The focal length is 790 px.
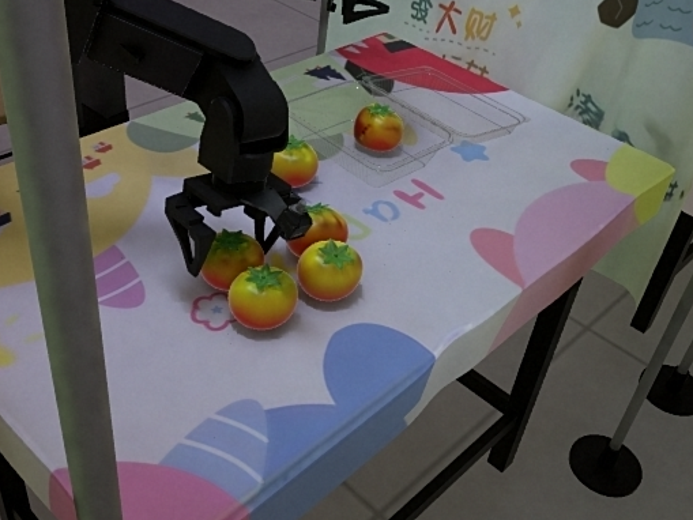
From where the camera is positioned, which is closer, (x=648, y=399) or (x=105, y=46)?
(x=105, y=46)

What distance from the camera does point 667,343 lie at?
1.462 meters

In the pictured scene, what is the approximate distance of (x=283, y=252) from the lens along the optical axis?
3.180 feet

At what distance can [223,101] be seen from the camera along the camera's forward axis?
2.503 feet

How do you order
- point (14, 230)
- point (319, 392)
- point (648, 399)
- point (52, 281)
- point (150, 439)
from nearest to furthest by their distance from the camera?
point (52, 281) → point (150, 439) → point (319, 392) → point (14, 230) → point (648, 399)

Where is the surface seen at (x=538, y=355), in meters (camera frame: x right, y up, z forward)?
(0.347, -0.174, 1.456)

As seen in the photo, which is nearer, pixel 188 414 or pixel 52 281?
pixel 52 281

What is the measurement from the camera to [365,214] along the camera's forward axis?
1.050 meters

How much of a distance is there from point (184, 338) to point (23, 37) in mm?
634

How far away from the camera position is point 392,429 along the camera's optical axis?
0.858m

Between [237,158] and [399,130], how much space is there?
1.378 feet

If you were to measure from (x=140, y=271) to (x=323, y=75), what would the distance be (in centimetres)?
58.2

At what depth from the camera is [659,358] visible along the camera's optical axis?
1487 mm

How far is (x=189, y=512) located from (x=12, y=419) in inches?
7.72

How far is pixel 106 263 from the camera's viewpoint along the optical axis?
91.8 centimetres

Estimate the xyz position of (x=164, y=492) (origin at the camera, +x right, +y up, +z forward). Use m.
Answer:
(-0.160, -0.203, 0.695)

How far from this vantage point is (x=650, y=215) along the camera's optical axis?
49.56 inches
